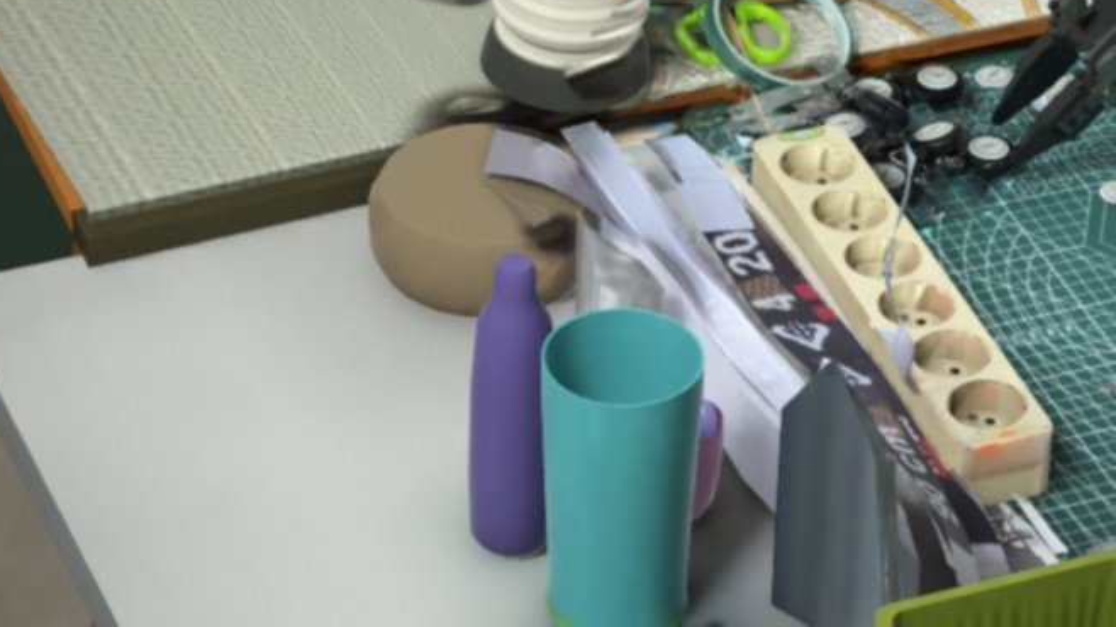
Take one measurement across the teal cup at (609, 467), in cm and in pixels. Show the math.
Real size ~ 7.2 cm
Edges: (544, 467), (694, 467)
Size in the image = 694 - 544 = 150 px
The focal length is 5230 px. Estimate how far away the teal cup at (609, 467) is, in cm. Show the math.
Distance from the camera = focal length * real size / size in the image = 5230 * 7.2 / 150 = 251.0 cm
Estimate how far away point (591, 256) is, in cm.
265.1
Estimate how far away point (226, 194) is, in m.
2.81
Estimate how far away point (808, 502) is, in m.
2.51
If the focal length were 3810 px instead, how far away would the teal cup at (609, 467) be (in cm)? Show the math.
Distance from the camera = focal length * real size / size in the image = 3810 * 7.2 / 150 = 182.9 cm
